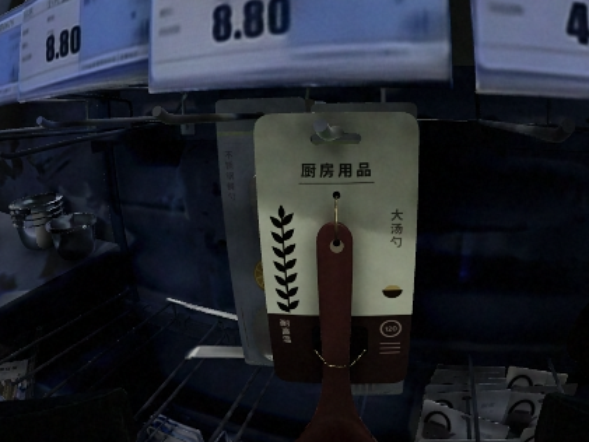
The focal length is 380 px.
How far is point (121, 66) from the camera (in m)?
0.103
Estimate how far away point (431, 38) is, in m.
0.080
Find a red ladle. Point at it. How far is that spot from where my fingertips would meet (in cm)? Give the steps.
Where the fingertips would meet: at (328, 441), depth ≈ 6.3 cm
Red ladle: at (315, 232), depth ≈ 16.8 cm
Forward = object depth - fingertip depth = 16.8 - 6.3 = 10.5 cm
Right of the fingertips ≈ -0.9 cm
Down from the fingertips ≈ -2.7 cm
Total distance = sqrt(forward^2 + right^2 + down^2) = sqrt(10.5^2 + (-0.9)^2 + (-2.7)^2) = 10.9 cm
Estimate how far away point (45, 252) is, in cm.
56.0
